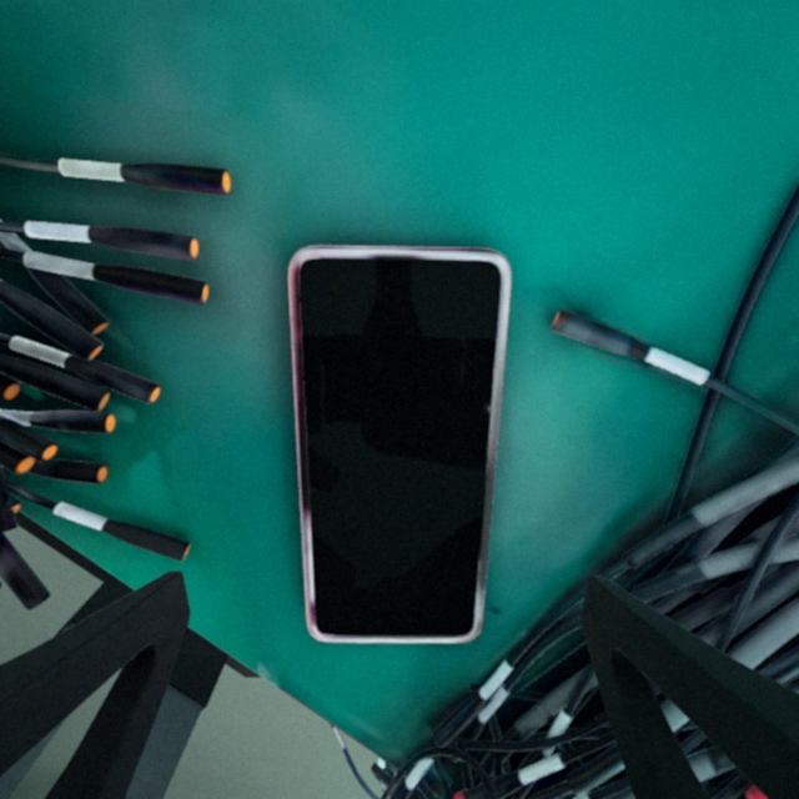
(1) Quick check: width of the pink smartphone?
A: 4cm
B: 8cm
Solution: B
(2) Where along the depth axis is the pink smartphone, counting from the camera?
A: 17cm
B: 12cm
Solution: A
